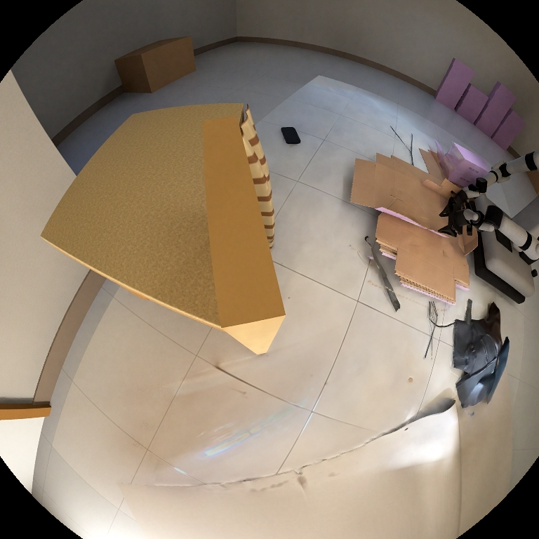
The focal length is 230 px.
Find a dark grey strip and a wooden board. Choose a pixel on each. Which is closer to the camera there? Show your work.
Dark grey strip: pixel (394, 304), depth ≈ 73.6 cm
Wooden board: pixel (254, 289), depth ≈ 10.1 cm
Comparison: 10.1 < 73.6
Closer: wooden board
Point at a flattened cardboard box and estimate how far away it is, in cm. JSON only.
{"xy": [420, 253], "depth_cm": 73.5}
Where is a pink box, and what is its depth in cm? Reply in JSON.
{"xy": [458, 160], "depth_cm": 92.3}
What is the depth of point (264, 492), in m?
0.475
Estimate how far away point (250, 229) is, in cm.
11.4
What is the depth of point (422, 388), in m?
0.617
